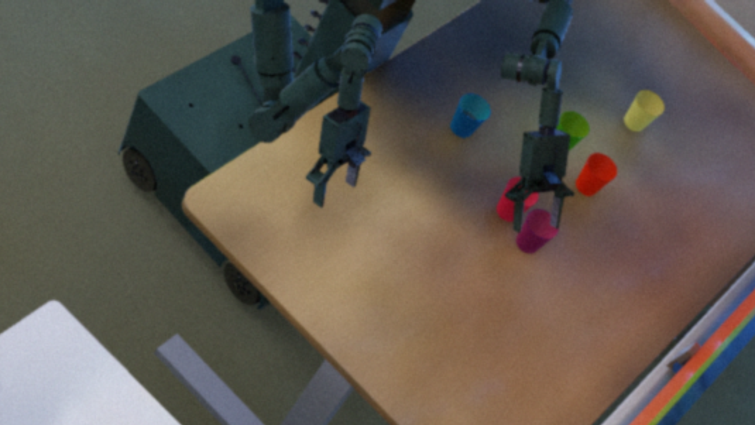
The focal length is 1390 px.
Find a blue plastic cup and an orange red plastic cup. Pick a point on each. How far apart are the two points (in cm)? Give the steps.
Blue plastic cup: pixel (467, 116), depth ≈ 311.8 cm
Orange red plastic cup: pixel (589, 180), depth ≈ 318.9 cm
Offset in the image plane ≈ 31.4 cm
Depth offset = 318.9 − 311.8 = 7.1 cm
Total distance = √(offset in the image plane² + depth offset²) = √(31.4² + 7.1²) = 32.2 cm
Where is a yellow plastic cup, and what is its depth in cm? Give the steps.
Location: (648, 99)
Edge pixels: (634, 131), (655, 93)
Size in pixels = √((655 − 634)² + (131 − 93)²) = 43 px
Actual size ≈ 10.4 cm
Distance from the camera = focal length × actual size / size in pixels = 1390 × 10.4 / 43 = 336.2 cm
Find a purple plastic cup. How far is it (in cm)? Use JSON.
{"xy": [542, 230], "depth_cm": 309.3}
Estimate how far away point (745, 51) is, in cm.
365.7
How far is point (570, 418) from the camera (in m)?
2.906
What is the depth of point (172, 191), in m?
3.548
